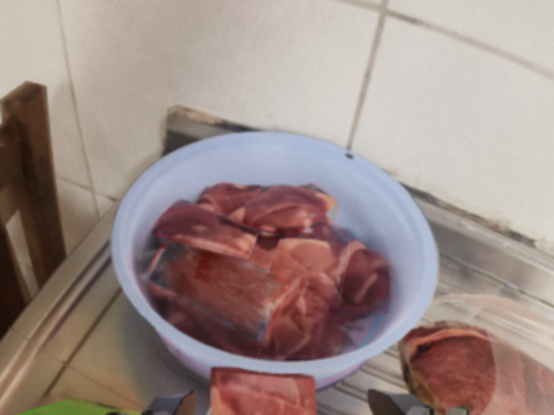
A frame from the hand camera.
Relative to the camera, the blue bowl @ <314, 160> sits at a depth of 43.5 cm.
The depth of point <246, 271> is 37.8 cm.
Point <22, 95> appears at a camera distance of 40.0 cm.
The distance between the camera and point <30, 212> comes out to 49.8 cm.
The camera is separated from point <142, 248> by 36.0 cm.
From the camera's viewpoint, the closer of point <6, 325> and point <473, 378> is point <473, 378>.
Point <149, 185> is at a depth of 37.5 cm.
The actual distance between point <6, 325> and the blue bowl @ <314, 160> is close to 45.4 cm.
